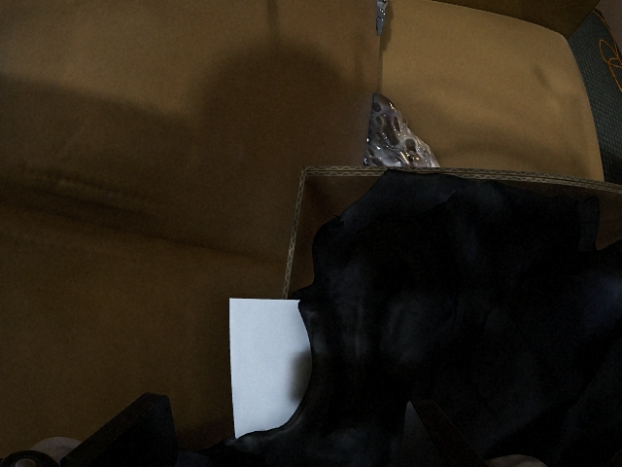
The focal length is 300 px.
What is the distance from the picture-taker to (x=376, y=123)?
1.290 ft

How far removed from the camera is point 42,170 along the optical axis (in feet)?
0.274

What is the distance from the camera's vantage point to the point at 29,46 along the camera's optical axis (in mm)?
65

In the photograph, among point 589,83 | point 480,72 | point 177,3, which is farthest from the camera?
point 589,83

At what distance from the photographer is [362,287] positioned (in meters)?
0.147

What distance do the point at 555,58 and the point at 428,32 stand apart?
284 millimetres

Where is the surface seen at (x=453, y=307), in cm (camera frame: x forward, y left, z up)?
(13.4, -6.9, -3.6)

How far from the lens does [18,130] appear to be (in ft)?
0.234

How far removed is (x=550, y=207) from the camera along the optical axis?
0.154 m

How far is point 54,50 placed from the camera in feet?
0.246

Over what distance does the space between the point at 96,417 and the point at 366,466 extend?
129mm

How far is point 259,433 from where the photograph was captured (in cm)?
13.5

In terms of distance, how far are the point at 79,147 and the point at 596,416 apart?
0.236 m

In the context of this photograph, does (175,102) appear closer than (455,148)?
Yes

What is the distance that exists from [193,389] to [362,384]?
9.0 cm

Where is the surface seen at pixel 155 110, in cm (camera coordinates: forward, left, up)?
(12.3, 7.3, 5.8)

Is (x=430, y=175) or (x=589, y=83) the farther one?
(x=589, y=83)

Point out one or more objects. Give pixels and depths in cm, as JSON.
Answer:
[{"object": "flat white sheet", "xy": [286, 364], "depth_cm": 15.2}]
